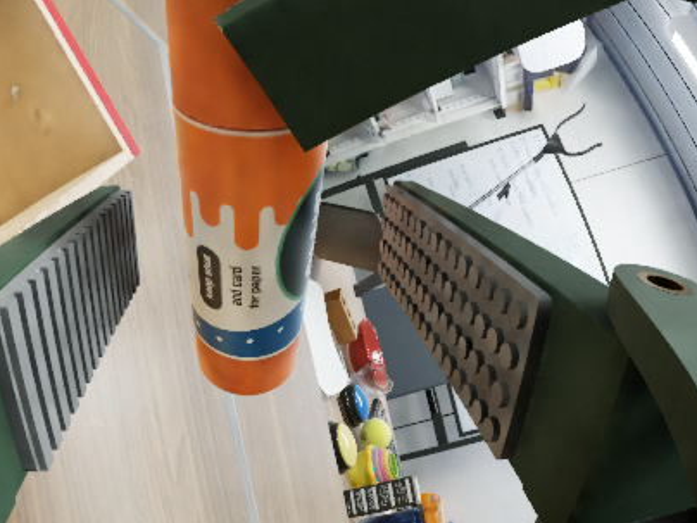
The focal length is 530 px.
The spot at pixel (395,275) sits 0.111m from the camera.
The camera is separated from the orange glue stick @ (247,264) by 0.099m.
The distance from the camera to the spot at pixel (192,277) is 0.109m.
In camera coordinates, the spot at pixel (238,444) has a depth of 0.413m.
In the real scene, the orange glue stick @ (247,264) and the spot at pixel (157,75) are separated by 0.504m, point to point.
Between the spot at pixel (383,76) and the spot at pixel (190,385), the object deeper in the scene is the spot at pixel (190,385).
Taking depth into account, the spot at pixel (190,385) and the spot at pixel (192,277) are 0.291m apart.
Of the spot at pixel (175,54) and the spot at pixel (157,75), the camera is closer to the spot at pixel (175,54).
